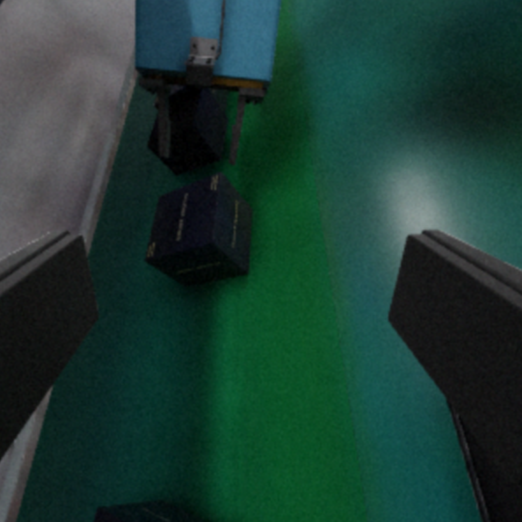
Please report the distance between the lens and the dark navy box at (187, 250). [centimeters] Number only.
33.0
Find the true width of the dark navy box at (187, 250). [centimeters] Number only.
11.3
